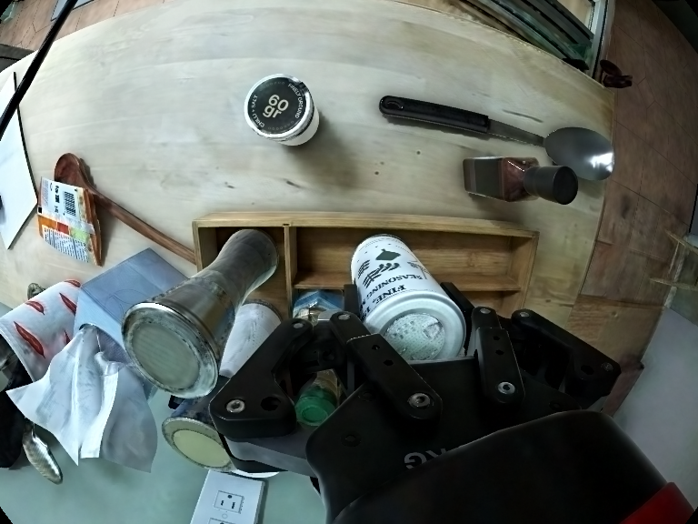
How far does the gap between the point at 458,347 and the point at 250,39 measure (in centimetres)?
34.7

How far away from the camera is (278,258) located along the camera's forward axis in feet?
1.026

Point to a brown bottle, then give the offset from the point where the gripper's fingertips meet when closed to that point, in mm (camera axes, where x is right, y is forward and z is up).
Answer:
(493, 178), offset (99, 63, 94)

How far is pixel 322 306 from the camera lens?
26.8 centimetres

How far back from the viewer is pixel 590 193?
306 mm

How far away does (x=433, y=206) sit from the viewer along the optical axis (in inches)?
12.23

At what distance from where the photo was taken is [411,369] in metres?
0.079

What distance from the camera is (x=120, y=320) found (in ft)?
0.674

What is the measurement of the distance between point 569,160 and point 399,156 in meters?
0.226

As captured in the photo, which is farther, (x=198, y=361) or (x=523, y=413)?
(x=198, y=361)

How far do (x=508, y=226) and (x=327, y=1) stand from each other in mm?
319

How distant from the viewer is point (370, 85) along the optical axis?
269 mm

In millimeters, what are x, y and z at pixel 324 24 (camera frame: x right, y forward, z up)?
(-26, 244, 256)

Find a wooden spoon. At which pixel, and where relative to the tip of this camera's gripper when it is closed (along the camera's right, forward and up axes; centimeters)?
(63, 171), offset (-44.2, 9.8, 15.2)

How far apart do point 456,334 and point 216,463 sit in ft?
0.624

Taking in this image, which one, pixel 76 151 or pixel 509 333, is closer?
pixel 509 333

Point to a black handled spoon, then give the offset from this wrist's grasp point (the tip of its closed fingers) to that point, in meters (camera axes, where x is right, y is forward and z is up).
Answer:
[571,152], offset (0.254, 0.112, 0.160)

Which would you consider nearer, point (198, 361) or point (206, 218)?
point (198, 361)

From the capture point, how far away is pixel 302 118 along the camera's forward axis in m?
0.202

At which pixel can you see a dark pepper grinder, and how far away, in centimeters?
[195,319], 13.5 centimeters

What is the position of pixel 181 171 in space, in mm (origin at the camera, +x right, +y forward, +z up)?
(-193, 289, 104)
